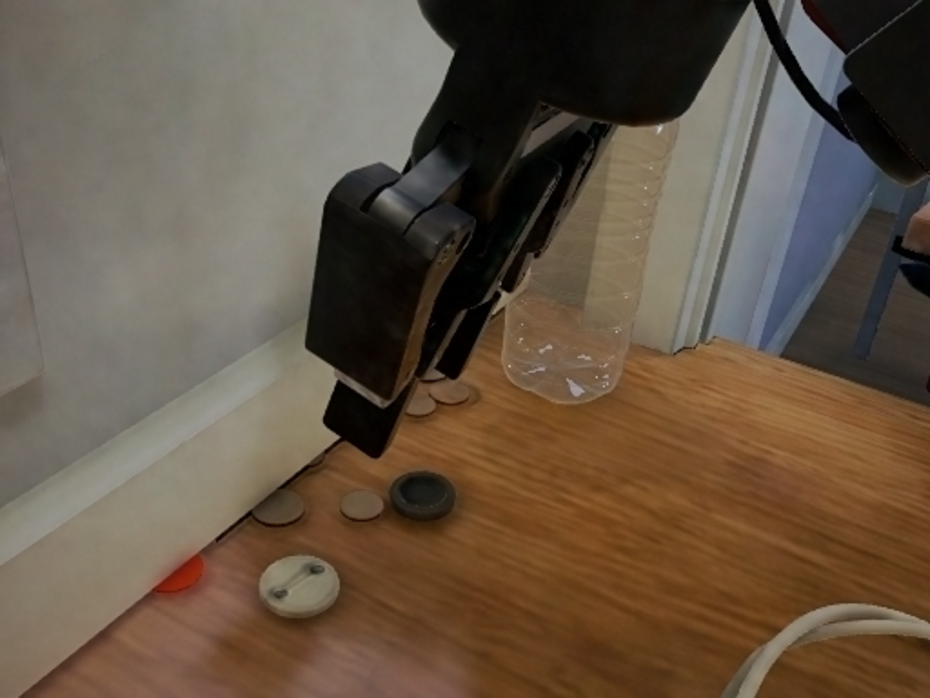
the white oval disc at (313, 588), width Answer: about 2.8 centimetres
What's the spatial distance between the white oval disc at (313, 588) and the orange chip at (175, 584)? Answer: about 4.9 centimetres
distance from the small dark round cap at (413, 502) to the plain coin at (269, 509)? Answer: about 5.7 centimetres
Can you estimate how wide the small dark round cap at (413, 502) actually is? Answer: about 2.7 centimetres
